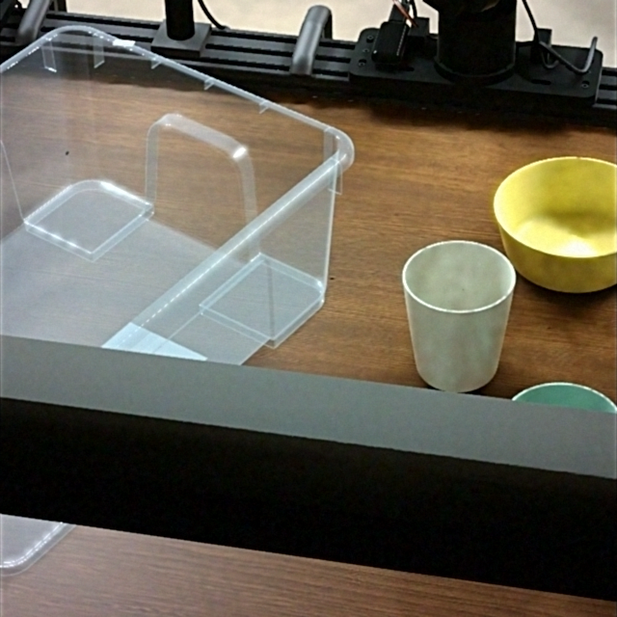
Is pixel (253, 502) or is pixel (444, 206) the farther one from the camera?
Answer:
pixel (444, 206)
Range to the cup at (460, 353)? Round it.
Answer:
5 feet
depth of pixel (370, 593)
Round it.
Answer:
5 feet
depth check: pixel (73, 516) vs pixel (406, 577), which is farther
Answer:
pixel (406, 577)
